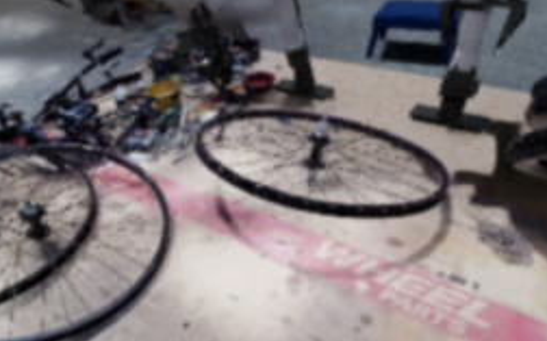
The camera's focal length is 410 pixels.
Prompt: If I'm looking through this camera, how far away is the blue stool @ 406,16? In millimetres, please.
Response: 1615 mm

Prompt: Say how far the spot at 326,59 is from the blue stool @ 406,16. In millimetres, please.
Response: 308 mm

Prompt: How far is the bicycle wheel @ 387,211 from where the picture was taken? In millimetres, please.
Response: 778 mm

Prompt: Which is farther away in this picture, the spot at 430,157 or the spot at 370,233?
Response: the spot at 430,157

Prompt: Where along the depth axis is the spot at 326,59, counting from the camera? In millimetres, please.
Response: 1738 mm

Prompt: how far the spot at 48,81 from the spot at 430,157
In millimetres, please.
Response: 1519 mm

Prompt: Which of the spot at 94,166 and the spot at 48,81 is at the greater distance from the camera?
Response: the spot at 48,81

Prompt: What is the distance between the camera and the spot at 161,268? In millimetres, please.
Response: 816 mm

